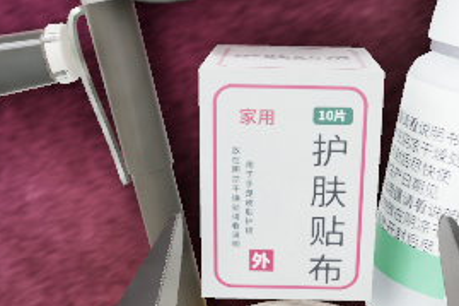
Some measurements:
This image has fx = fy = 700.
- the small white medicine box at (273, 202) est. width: 1.3 inches
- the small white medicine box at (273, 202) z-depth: 5.2 inches
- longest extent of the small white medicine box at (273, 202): 2.1 inches
